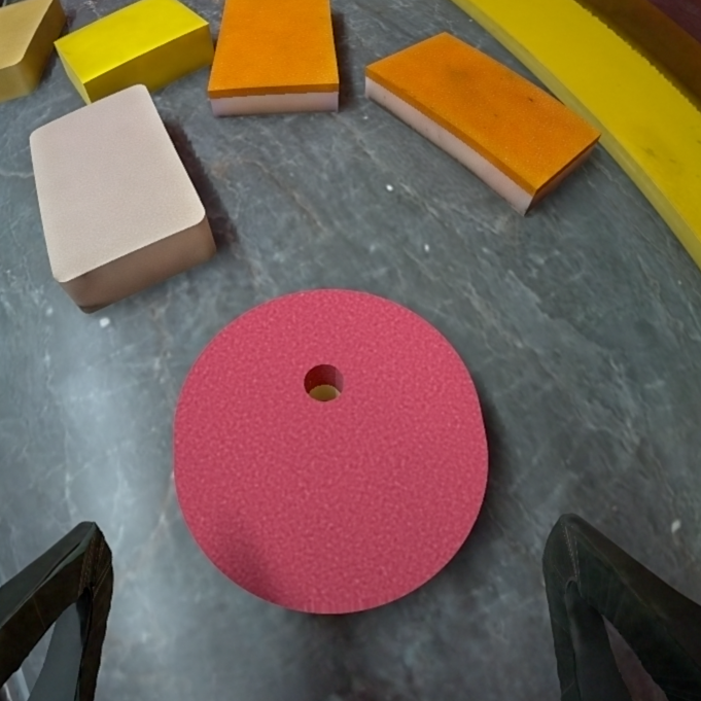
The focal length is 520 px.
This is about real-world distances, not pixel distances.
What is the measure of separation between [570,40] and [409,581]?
34.5 centimetres

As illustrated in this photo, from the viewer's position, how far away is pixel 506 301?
218mm

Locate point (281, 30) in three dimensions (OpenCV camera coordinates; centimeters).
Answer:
(-3.9, -19.0, 26.4)

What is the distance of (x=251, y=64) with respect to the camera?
0.249m

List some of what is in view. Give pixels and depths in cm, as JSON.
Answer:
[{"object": "pale cleaning sponge", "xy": [98, 237], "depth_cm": 19.2}, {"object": "orange cleaning sponge", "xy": [528, 130], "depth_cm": 23.3}, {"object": "pink round cleaning sponge", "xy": [267, 477], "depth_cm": 14.8}]

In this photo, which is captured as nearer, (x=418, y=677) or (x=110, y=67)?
(x=418, y=677)

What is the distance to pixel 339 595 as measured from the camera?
0.445 ft

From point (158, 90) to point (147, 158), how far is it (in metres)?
0.096

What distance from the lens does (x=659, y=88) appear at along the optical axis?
0.275 metres

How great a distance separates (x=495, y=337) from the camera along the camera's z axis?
0.211m

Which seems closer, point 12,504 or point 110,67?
point 12,504

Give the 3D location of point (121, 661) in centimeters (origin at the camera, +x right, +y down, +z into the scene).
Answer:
(-8.0, 11.6, 15.2)

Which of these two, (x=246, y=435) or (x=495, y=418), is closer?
(x=246, y=435)

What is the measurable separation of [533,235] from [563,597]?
18.2 cm

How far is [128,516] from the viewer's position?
0.574ft

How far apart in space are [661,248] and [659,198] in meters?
0.029

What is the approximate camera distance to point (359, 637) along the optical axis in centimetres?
16.2

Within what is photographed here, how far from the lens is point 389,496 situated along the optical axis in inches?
5.82
